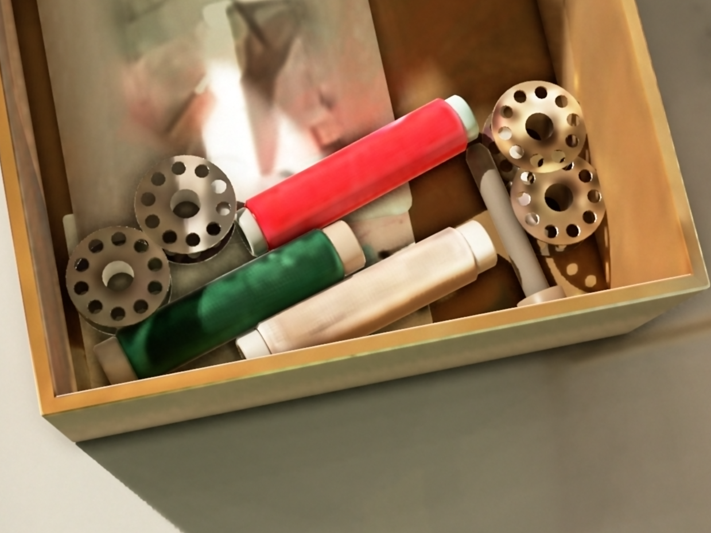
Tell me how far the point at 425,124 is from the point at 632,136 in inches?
1.75

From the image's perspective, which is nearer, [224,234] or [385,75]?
[224,234]

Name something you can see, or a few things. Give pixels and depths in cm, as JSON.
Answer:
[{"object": "green thread spool", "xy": [209, 318], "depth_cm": 27.5}, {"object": "beige thread spool", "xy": [404, 286], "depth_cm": 28.1}, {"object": "slim grey rod", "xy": [502, 202], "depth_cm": 29.5}, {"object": "metal bobbin", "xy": [111, 307], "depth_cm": 27.4}, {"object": "red thread spool", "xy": [425, 148], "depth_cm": 28.8}]

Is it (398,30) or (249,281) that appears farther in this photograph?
(398,30)

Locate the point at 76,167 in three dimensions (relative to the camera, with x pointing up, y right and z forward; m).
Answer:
(0.021, -0.059, 0.291)

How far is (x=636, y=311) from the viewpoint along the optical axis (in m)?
0.265

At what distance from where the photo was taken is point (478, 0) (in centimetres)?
31.1

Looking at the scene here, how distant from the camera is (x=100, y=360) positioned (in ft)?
0.893

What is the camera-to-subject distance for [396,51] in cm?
30.6

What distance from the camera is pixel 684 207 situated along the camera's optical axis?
0.254 metres

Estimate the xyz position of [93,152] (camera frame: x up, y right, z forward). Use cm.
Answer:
(2.4, -5.6, 29.1)

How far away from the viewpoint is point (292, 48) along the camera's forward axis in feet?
0.982

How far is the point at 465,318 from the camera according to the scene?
0.245m

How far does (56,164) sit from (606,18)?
4.69 inches

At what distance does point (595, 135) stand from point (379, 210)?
0.049 m

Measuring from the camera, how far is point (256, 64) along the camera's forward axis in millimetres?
298

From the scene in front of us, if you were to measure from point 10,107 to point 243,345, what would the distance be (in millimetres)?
66

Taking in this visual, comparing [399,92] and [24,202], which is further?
[399,92]
